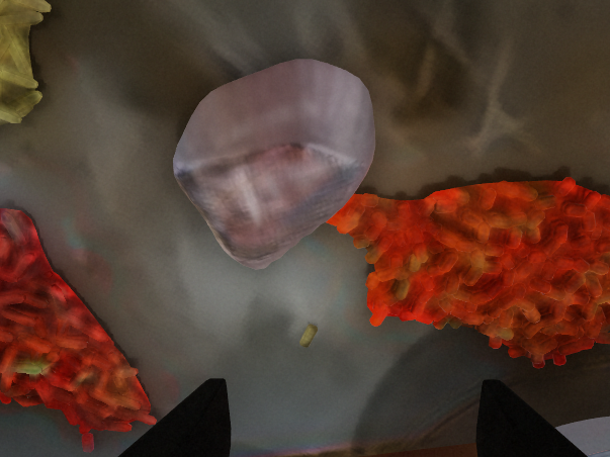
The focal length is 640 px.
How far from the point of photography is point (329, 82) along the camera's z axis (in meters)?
0.156

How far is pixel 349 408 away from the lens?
21.3cm

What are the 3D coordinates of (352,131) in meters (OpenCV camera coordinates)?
(0.012, -0.024, 0.158)

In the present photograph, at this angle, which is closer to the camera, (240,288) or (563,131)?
(563,131)

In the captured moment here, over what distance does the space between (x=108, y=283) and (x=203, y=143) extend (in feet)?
0.211

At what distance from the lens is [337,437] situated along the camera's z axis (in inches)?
8.61

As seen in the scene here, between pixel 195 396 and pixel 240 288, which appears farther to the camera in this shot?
pixel 240 288

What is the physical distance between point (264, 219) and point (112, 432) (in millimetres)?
108

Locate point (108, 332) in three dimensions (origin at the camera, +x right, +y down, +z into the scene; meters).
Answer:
(-0.061, 0.032, 0.206)

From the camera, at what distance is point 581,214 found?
0.546ft

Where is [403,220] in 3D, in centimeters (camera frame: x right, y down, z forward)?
(2.8, -0.2, 17.7)

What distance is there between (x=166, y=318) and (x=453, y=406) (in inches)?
3.85

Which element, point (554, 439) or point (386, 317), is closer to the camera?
point (554, 439)

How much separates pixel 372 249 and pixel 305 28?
0.063 meters

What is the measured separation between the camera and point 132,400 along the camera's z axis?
0.691 feet

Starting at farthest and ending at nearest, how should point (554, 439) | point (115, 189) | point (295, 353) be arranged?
point (295, 353), point (115, 189), point (554, 439)

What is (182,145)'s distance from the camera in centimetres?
16.4

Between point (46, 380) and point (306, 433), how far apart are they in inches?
3.35

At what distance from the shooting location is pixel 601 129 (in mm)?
165

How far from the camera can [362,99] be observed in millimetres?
159

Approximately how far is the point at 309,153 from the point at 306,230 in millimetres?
23

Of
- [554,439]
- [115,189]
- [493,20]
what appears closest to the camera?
[554,439]

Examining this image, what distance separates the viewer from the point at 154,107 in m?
0.173
